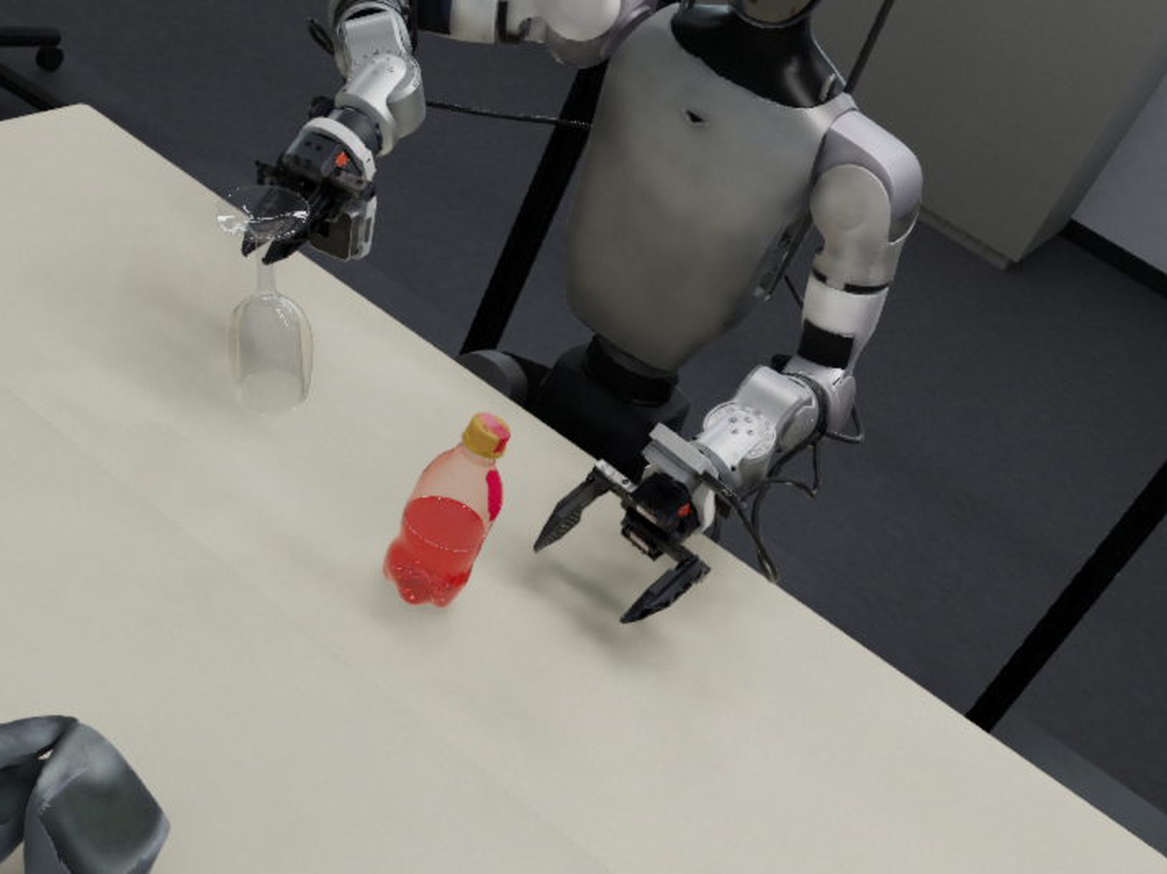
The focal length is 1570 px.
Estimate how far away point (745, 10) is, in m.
1.25
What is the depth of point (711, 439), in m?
1.21
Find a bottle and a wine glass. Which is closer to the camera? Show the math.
Bottle: pixel (452, 521), depth: about 108.7 cm
Wine glass: pixel (274, 347), depth: about 120.6 cm
Depths: 108.7 < 120.6
Closer to the camera: bottle
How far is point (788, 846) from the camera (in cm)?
108.4
